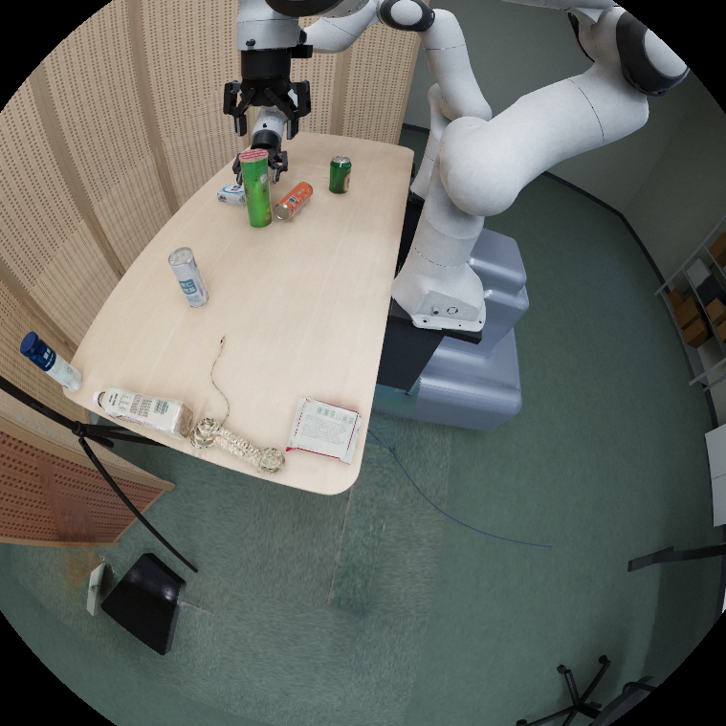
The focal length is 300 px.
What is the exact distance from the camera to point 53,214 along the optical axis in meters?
0.702

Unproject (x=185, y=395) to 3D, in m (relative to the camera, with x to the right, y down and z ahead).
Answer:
(-0.329, 0.061, 0.492)

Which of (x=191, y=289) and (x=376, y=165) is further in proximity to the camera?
(x=376, y=165)

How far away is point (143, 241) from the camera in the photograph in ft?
4.411

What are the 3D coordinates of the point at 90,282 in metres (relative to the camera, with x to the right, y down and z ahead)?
(-1.418, -0.416, 1.084)

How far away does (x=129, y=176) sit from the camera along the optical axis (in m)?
1.016

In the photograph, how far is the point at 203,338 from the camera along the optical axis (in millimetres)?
553

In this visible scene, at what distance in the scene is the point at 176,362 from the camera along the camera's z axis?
52.1 centimetres

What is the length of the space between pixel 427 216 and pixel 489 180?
0.175m

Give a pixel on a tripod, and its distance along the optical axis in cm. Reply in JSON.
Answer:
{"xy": [79, 429], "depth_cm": 45.9}

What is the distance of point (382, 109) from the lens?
131.8 cm

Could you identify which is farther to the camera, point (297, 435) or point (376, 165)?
point (376, 165)

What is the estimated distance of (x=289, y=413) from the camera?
0.506 meters

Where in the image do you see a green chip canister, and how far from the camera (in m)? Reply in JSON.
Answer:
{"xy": [261, 209], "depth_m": 0.682}

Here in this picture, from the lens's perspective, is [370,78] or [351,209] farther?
[370,78]

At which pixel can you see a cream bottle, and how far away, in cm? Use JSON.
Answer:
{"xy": [177, 413], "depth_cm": 42.0}

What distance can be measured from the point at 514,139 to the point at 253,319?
1.816 ft

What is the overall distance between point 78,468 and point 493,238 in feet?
4.400

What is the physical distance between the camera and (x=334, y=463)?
1.560 feet

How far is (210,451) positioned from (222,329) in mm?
248

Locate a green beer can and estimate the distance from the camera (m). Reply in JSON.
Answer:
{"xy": [341, 181], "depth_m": 0.798}

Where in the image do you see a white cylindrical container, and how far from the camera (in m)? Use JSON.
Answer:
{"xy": [70, 374], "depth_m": 0.420}
